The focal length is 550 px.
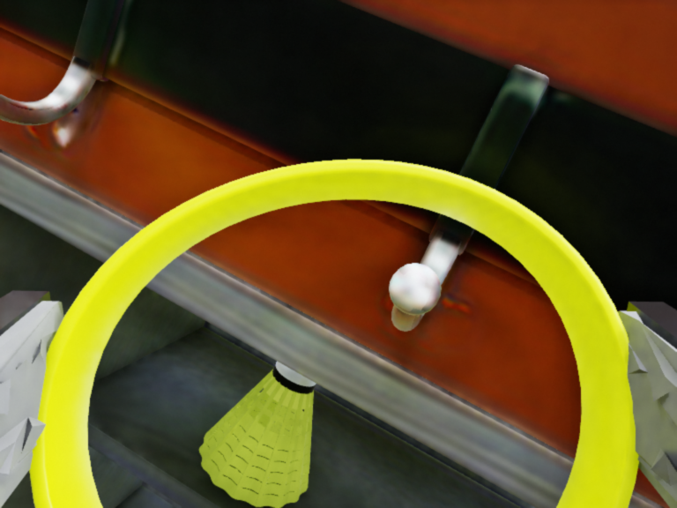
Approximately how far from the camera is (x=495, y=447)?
10.1 cm

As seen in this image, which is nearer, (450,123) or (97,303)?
(97,303)

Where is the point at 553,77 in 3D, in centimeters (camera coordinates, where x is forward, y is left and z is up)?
(9.0, -3.5, 2.9)

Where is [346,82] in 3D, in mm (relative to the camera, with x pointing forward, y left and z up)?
(97, -1, 30)

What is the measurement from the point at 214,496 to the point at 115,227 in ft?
0.619

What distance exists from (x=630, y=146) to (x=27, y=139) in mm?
121

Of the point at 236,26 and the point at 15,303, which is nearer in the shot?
the point at 15,303

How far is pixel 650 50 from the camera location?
86 millimetres

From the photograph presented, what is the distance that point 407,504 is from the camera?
0.316 metres

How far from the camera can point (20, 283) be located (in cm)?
21.5

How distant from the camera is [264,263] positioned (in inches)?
4.33

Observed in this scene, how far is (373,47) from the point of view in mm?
94

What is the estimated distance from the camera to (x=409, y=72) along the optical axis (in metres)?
0.093

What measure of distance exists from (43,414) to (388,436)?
341mm

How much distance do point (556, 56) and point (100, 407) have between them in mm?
277

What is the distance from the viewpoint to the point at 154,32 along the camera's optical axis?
0.347 feet

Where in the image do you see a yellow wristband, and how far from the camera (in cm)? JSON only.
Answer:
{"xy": [170, 233], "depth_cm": 6.7}

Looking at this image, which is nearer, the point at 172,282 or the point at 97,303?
the point at 97,303
